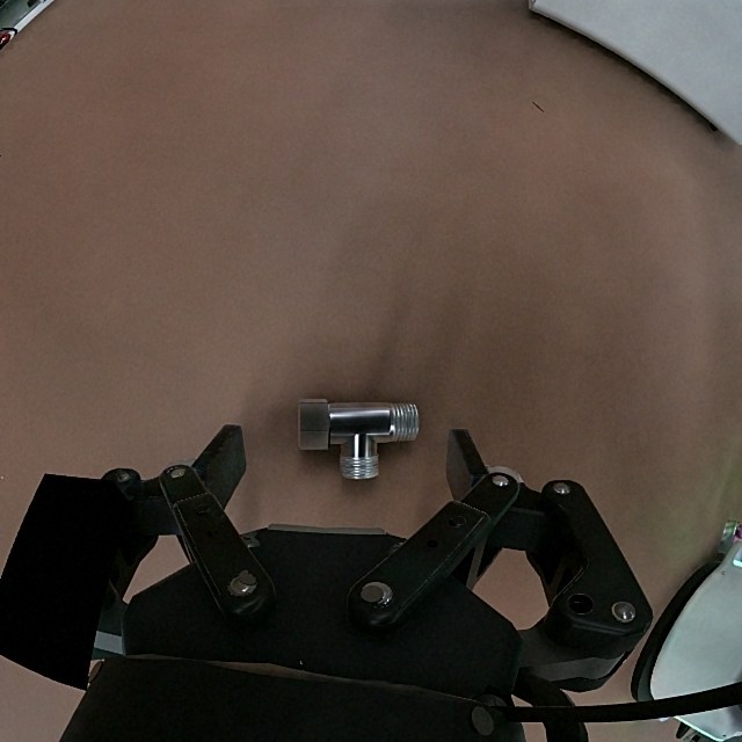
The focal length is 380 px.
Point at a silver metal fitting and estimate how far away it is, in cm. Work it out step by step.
Pixel: (357, 433)
Opposite edges: (355, 478), (358, 402)
Size in the image = sqrt((358 - 355)^2 + (478 - 402)^2) = 76 px
Real size: about 3.7 cm
Depth = focal length * real size / size in the image = 380 * 3.7 / 76 = 18.5 cm
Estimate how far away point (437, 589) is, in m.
0.07
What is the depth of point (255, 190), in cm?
20.9
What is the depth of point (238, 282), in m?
0.20
